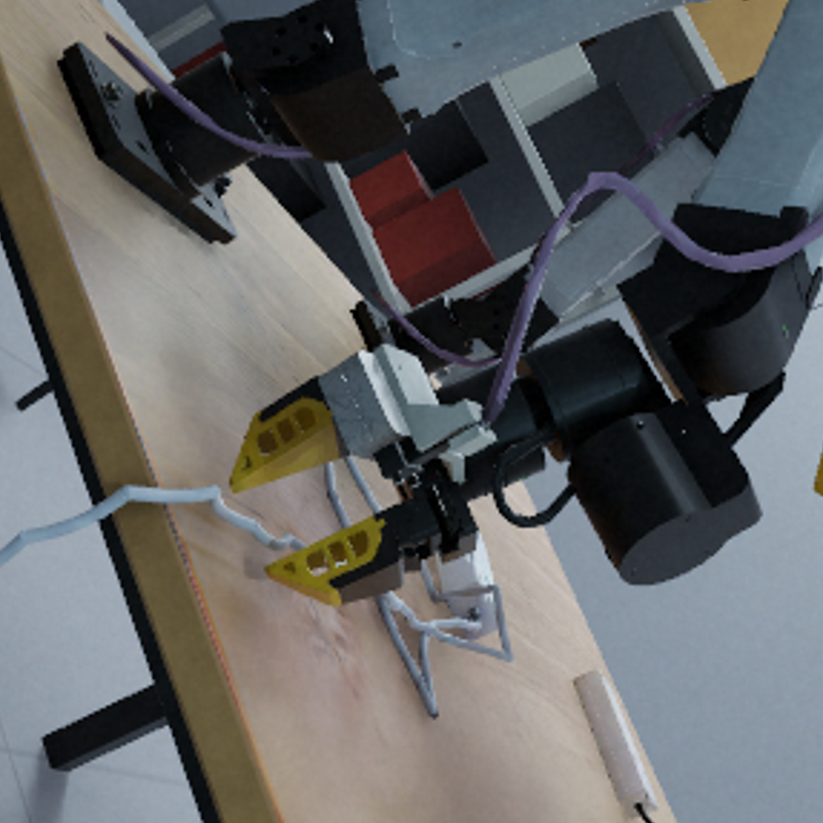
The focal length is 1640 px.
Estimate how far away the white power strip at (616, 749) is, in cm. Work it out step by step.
Actual span ≈ 15.5 cm
Edge pixels: (587, 674), (638, 805)
Span in the image = √((638 − 587)² + (805 − 674)²) = 141 px
Distance from the camera = focal length × actual span / span in the image = 1640 × 15.5 / 141 = 180.3 cm
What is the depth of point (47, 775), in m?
2.267
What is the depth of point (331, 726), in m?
0.817
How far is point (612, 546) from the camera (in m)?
0.747
